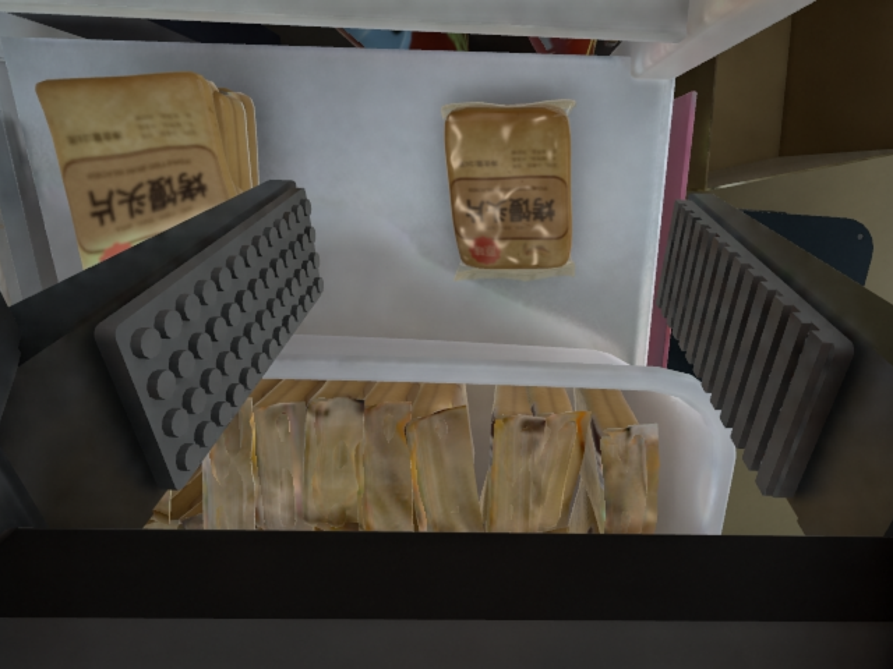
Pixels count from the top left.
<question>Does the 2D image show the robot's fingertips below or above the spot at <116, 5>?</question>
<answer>below</answer>
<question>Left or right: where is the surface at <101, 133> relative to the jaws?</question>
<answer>left</answer>
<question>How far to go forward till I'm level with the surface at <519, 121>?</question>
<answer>4.6 in</answer>
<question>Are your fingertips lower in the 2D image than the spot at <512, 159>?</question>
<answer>yes</answer>
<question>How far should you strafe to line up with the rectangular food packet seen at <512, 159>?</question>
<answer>right: 0.2 in</answer>
